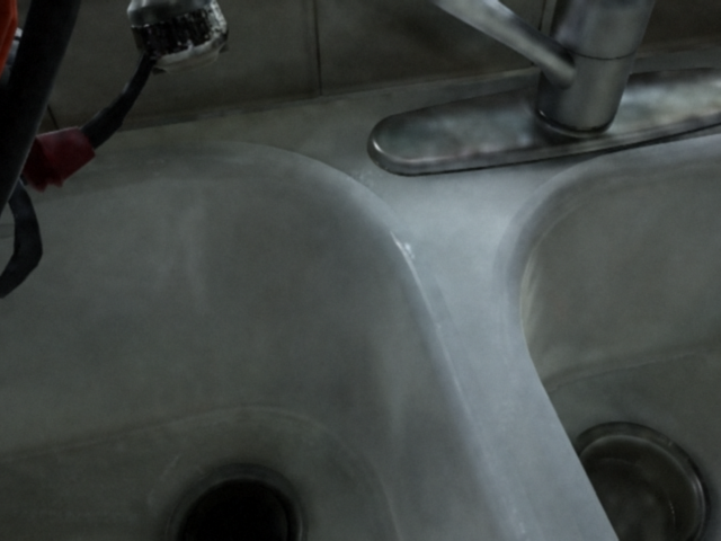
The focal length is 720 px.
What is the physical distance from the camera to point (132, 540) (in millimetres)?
533

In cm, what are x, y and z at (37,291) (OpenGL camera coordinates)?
(-19.9, -1.3, -45.1)

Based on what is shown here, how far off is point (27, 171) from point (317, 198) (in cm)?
18.6

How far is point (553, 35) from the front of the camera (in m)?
0.392

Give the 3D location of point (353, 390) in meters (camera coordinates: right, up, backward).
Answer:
(-0.005, -0.085, -0.512)

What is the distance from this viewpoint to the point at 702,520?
0.492 meters

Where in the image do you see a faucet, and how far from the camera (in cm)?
(393, 143), 41.3 cm

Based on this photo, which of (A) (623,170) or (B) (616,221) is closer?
(A) (623,170)

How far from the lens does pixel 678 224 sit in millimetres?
472

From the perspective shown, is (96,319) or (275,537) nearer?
(96,319)

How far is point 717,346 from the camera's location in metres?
0.575

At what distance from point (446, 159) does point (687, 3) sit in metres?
0.214

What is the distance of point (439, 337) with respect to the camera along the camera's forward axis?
0.344m

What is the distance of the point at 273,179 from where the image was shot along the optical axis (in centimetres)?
42.2

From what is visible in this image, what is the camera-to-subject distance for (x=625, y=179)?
1.399 feet

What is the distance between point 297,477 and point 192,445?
0.284 feet

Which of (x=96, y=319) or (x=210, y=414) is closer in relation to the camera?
(x=96, y=319)

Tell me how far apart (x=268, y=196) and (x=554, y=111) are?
174 millimetres
